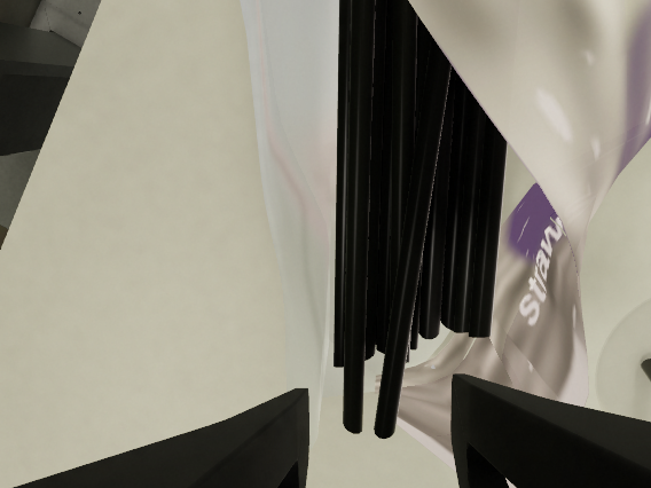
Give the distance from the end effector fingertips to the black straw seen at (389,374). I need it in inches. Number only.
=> 3.6
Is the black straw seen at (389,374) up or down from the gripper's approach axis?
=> down
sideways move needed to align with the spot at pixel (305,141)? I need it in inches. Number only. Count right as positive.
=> -1.2
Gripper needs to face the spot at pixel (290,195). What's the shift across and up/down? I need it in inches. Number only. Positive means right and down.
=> -1.5, -1.2
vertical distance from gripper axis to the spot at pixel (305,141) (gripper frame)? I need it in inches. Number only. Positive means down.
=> -2.2
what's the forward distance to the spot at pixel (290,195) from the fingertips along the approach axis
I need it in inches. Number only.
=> 4.7
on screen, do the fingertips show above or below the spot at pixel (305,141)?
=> below
